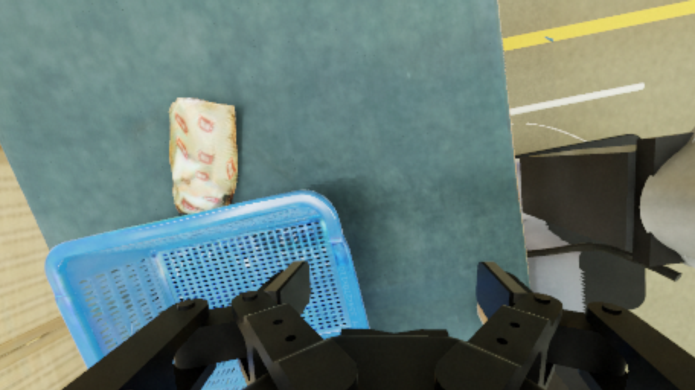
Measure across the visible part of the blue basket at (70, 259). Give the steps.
True size ≈ 35.3 cm
Edge pixels: (64, 318), (350, 255)
Apparent size = √((350 − 64)² + (318 − 255)²) = 293 px
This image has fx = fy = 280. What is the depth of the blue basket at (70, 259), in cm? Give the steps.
Depth = focal length × true size ÷ apparent size = 280 × 35.3 ÷ 293 = 33.7 cm
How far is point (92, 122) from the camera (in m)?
0.39
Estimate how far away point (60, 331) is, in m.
0.80
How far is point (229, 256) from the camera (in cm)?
42.1
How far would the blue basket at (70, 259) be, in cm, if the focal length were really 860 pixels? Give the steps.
Depth = focal length × true size ÷ apparent size = 860 × 35.3 ÷ 293 = 103.6 cm
